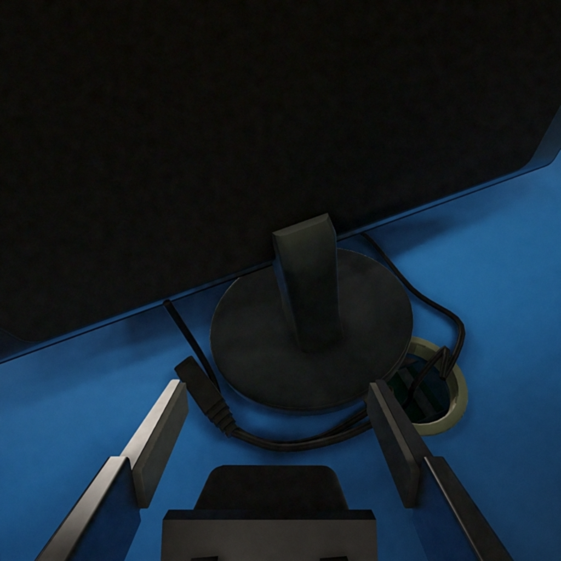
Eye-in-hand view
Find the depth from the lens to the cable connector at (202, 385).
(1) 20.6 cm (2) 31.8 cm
(1)
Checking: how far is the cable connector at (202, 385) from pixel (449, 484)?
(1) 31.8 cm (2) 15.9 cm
(2)
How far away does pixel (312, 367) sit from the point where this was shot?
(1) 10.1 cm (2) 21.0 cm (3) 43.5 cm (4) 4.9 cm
(2)
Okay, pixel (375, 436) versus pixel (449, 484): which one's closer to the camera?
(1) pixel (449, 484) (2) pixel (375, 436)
(1)
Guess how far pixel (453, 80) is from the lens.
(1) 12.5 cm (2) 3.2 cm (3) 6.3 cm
(1)
